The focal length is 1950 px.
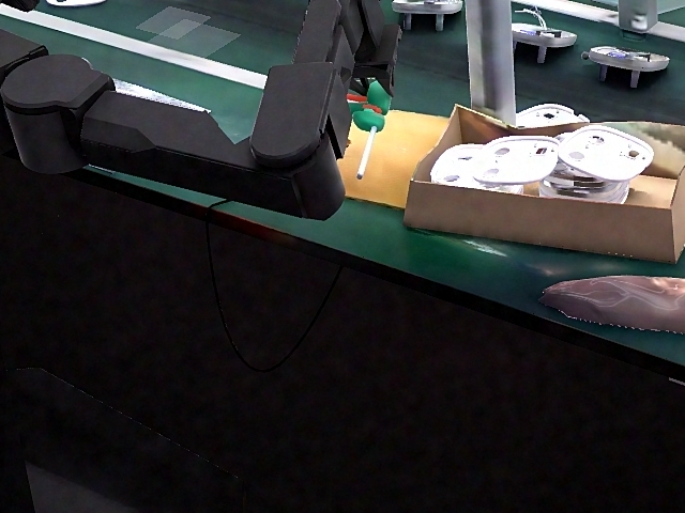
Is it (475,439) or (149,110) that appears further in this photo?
(475,439)

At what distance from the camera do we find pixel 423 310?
3.71m

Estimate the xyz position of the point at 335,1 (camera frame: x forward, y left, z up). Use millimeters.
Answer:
(2440, 9, 319)

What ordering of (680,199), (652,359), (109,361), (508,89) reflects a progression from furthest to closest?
(109,361) > (508,89) > (680,199) > (652,359)

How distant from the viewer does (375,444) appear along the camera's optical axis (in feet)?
11.09

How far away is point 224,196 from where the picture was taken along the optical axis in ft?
7.60

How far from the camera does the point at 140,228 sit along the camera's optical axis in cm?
404.7

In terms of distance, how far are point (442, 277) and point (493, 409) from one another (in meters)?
1.03

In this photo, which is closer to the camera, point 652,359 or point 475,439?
point 652,359

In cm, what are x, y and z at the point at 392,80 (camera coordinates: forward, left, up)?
(262.0, -6.7, 23.6)

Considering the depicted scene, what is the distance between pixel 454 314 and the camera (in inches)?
145.44

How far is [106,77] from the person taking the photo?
2.42 m

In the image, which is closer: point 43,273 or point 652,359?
point 652,359

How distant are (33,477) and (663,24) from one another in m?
1.19

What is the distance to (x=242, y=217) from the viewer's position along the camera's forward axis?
8.536 feet

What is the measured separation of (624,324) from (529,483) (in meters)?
0.98

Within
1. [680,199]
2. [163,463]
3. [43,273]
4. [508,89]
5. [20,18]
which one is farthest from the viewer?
[43,273]

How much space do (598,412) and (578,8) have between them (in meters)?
0.75

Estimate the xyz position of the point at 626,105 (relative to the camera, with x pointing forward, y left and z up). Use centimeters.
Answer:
(283.6, -41.2, 22.0)

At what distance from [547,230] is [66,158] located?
2.007 feet

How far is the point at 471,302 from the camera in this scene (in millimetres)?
2415

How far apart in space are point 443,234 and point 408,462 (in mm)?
889

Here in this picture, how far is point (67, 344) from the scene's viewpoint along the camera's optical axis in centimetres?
370.8
